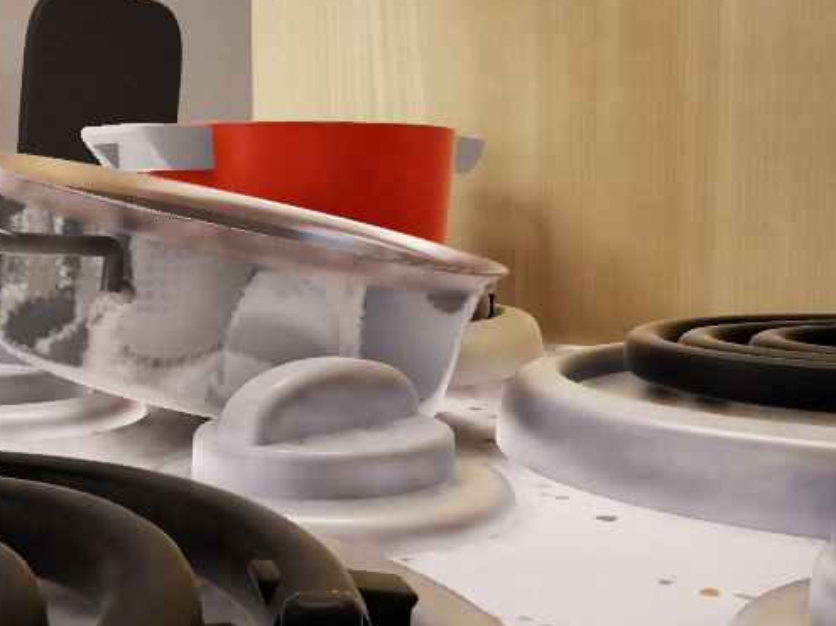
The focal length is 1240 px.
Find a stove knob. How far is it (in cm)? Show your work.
Location: (340, 446)
Edge pixels: (197, 429), (450, 429)
Size in pixels = 450 - 197 = 253 px
Real size ≈ 3.5 cm
Distance = focal length × real size / size in pixels = 1240 × 3.5 / 253 = 17.2 cm
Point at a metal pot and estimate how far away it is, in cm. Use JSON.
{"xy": [100, 260], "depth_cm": 18.8}
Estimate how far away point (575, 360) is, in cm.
24.3
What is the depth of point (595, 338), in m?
0.359
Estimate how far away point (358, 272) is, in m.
0.189
